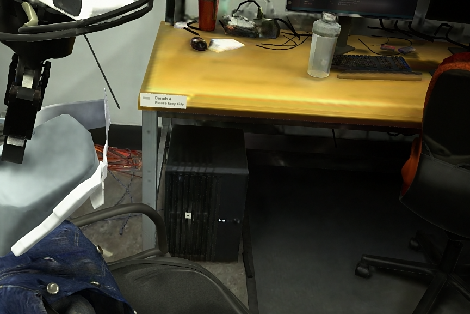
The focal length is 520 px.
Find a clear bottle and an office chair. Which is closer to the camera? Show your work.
Clear bottle: at (322, 41), depth ≈ 189.8 cm
Office chair: at (455, 116), depth ≈ 154.9 cm
Compare the depths: 154.9 < 189.8
Closer: office chair
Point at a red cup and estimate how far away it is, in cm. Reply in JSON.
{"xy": [205, 13], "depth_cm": 231.8}
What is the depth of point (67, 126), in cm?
63.6
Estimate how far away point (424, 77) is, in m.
2.070
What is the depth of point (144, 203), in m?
1.905
